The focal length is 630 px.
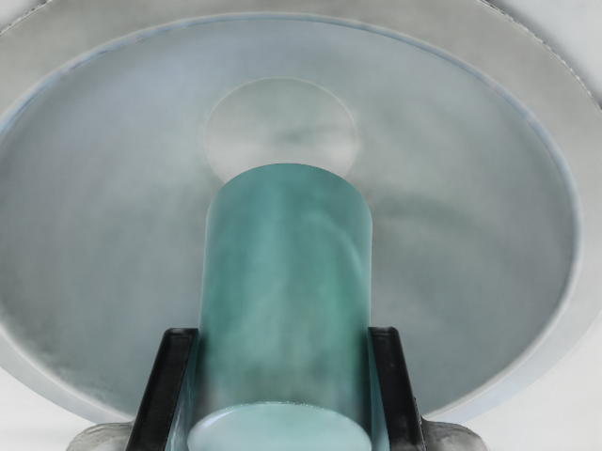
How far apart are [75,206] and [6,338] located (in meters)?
0.041

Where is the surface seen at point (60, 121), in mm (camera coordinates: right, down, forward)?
(-60, -26, 159)

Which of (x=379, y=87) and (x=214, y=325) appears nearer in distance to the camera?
(x=214, y=325)

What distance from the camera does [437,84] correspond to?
0.165 m

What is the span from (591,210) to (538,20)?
4.7cm

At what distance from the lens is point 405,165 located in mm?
199

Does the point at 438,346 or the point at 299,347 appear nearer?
the point at 299,347

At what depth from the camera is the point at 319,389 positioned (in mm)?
123

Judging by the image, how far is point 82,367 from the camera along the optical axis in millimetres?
188

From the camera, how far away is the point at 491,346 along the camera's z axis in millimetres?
185

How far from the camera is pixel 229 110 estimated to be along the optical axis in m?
0.194

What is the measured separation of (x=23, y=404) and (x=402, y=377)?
128mm

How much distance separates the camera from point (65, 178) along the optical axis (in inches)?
6.93

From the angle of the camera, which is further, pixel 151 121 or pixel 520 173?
pixel 151 121

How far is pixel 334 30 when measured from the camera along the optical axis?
6.37 inches

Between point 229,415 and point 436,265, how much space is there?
101 mm

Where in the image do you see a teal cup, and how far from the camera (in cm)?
(284, 368), 12.4 cm

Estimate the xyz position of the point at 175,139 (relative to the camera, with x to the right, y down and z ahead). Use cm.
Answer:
(-3.9, -2.7, 19.7)
